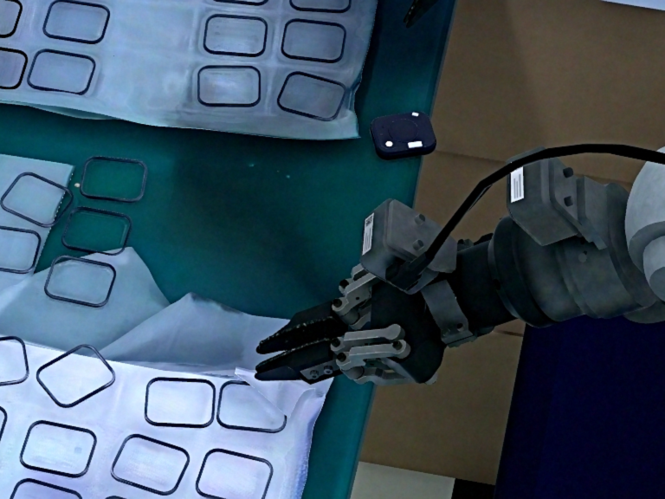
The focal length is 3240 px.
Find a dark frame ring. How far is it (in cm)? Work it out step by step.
Pixel: (191, 426)
Endpoints: (145, 401), (214, 404)
Size in the image = √((214 - 145)² + (404 - 401)²) = 69 px
Real size ≈ 4.3 cm
Distance = focal length × real size / size in the image = 3240 × 4.3 / 69 = 201.9 cm
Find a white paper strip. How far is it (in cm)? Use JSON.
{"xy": [4, 170], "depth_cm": 219.4}
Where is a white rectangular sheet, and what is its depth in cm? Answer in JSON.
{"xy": [151, 50], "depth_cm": 224.5}
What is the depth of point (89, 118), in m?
2.195
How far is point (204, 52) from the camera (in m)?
2.244
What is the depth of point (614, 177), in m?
2.577
